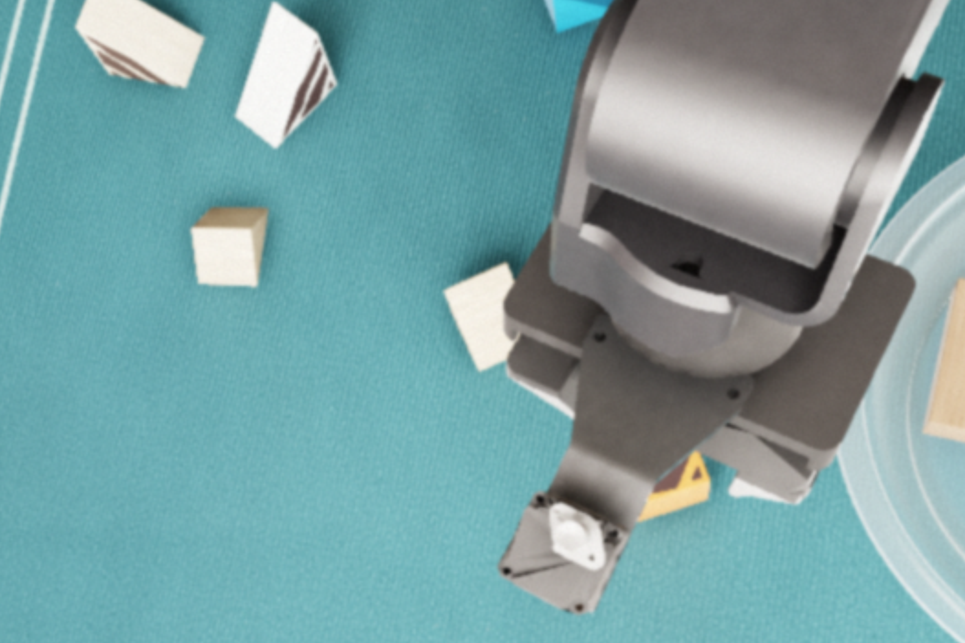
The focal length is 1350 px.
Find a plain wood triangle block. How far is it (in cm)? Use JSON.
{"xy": [240, 233], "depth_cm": 58.3}
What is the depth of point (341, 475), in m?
0.560
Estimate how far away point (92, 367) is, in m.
0.599
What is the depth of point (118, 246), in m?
0.614
